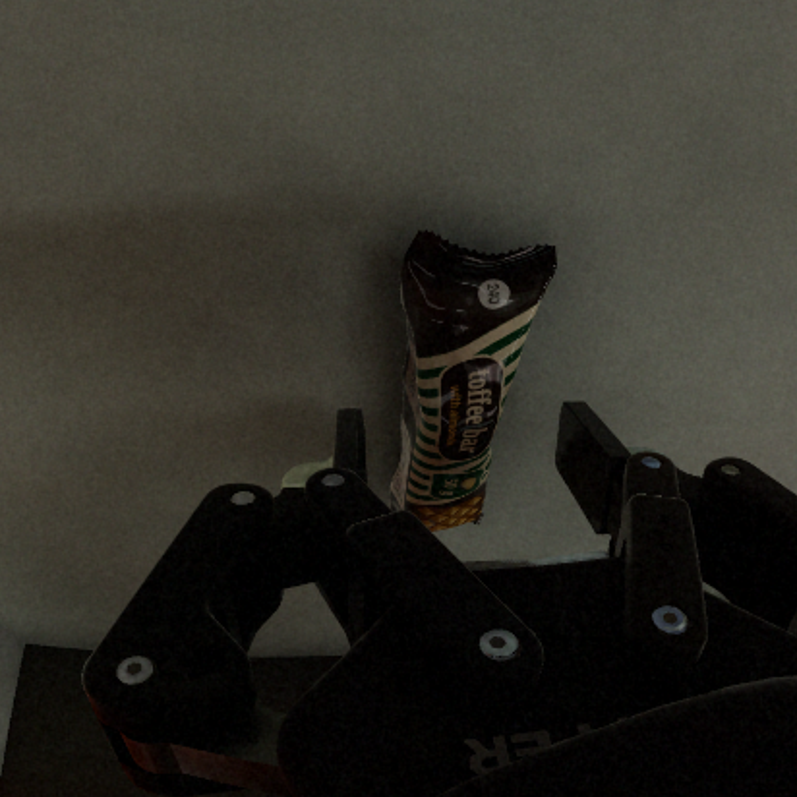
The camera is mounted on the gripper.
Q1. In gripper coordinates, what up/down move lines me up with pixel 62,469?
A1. Down by 1.4 inches

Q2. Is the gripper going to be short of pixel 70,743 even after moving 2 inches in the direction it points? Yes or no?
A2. Yes

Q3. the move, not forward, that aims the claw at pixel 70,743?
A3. Left by 8.5 inches, then down by 10.5 inches

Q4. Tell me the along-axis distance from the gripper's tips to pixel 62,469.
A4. 1.4 inches

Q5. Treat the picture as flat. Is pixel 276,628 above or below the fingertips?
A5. Below

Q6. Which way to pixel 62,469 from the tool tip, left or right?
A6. Left

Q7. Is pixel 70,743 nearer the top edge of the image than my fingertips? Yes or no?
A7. No

